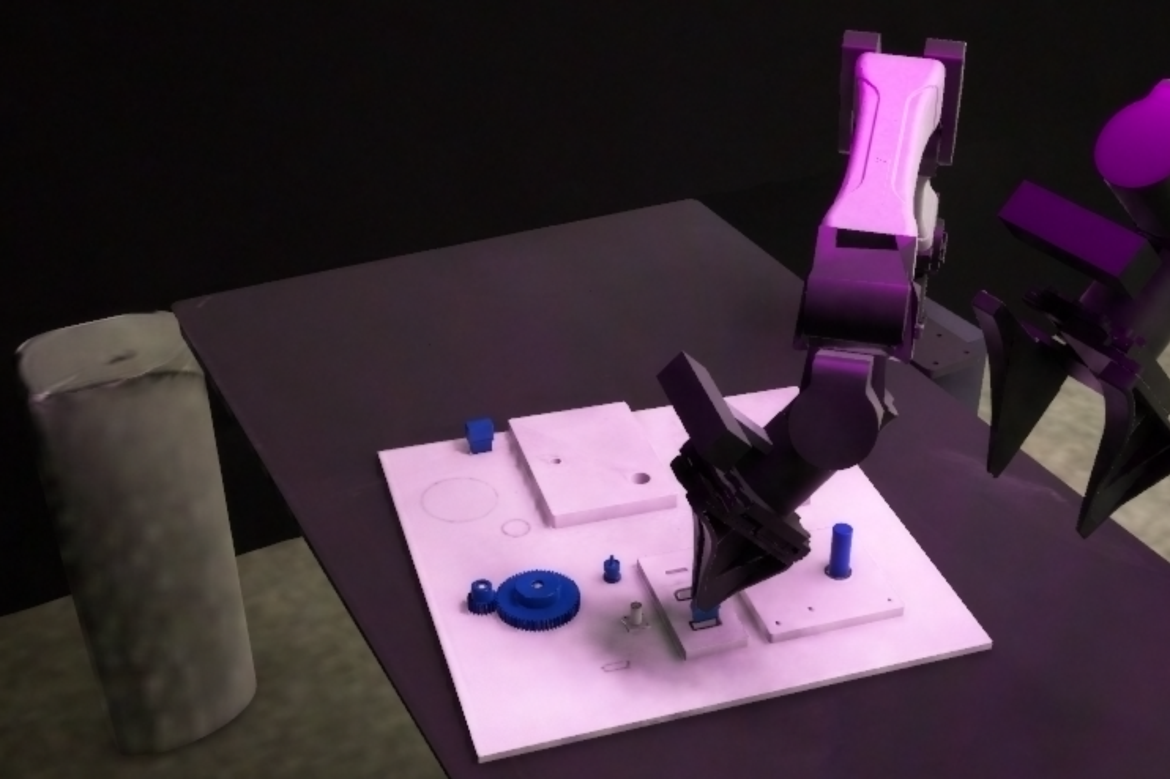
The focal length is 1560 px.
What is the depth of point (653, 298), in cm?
158.1
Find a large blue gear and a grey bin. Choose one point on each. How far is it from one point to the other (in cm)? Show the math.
Large blue gear: at (557, 598), depth ≈ 114.7 cm
Grey bin: at (128, 475), depth ≈ 184.0 cm
Difference across the image ≈ 60.5 cm
Depth difference = 184.0 - 114.7 = 69.3 cm
Total distance = √(difference across the image² + depth difference²) = √(60.5² + 69.3²) = 92.0 cm
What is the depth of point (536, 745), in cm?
104.0
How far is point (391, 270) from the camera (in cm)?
160.5
